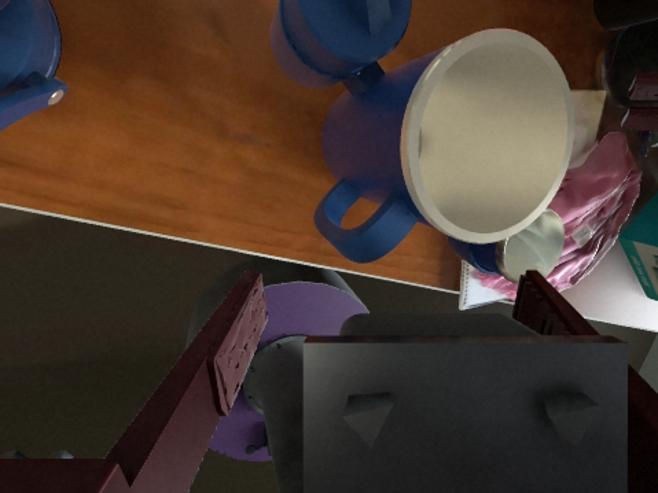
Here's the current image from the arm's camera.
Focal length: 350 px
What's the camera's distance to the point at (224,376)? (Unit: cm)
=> Approx. 9.9 cm
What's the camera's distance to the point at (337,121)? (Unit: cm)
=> Approx. 31.5 cm
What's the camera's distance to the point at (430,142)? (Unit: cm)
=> Approx. 37.6 cm
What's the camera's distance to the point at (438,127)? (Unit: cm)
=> Approx. 35.3 cm
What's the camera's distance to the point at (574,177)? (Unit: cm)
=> Approx. 45.8 cm
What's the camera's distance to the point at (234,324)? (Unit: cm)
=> Approx. 10.6 cm
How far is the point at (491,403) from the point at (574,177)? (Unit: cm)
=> Approx. 55.7 cm
